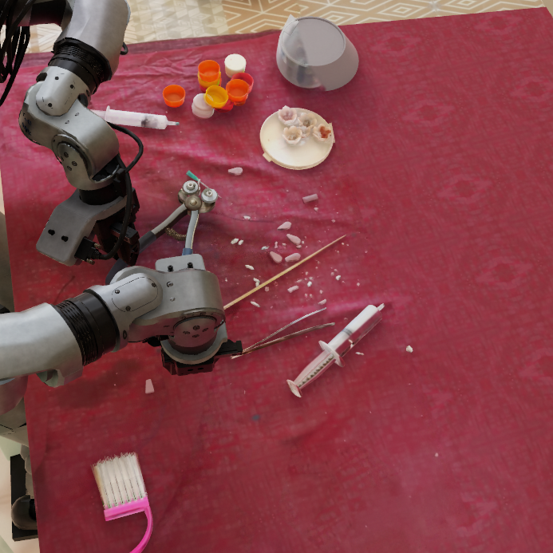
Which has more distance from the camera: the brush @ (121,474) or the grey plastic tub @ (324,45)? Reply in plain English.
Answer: The more distant is the grey plastic tub.
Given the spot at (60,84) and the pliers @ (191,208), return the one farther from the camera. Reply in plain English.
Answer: The pliers @ (191,208) is farther.
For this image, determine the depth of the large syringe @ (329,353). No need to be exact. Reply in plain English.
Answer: It's about 105 cm away.
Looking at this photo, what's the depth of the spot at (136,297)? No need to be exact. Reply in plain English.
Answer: The camera is 79 cm from the spot at (136,297).
